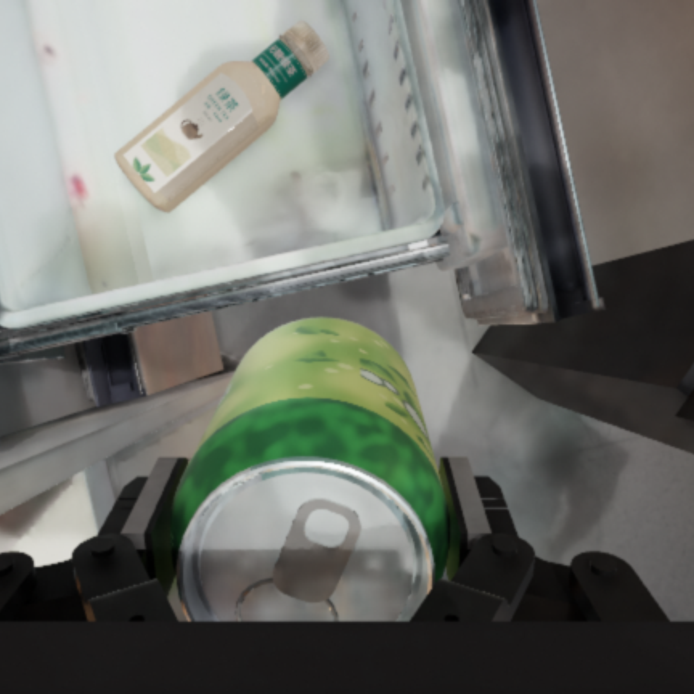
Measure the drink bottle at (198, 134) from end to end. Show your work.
Actual size ≈ 17.9 cm
Edges: (136, 187), (300, 50)
Apparent size = sqrt((300 - 136)^2 + (187 - 50)^2) = 214 px
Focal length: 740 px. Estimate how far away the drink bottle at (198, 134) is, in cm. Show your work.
Depth = focal length * actual size / apparent size = 740 * 17.9 / 214 = 61.9 cm
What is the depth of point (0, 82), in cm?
60.4
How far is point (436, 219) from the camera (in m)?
0.527
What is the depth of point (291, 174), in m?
0.673
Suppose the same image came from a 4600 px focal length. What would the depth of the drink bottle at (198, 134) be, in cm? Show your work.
Depth = focal length * actual size / apparent size = 4600 * 17.9 / 214 = 384.8 cm
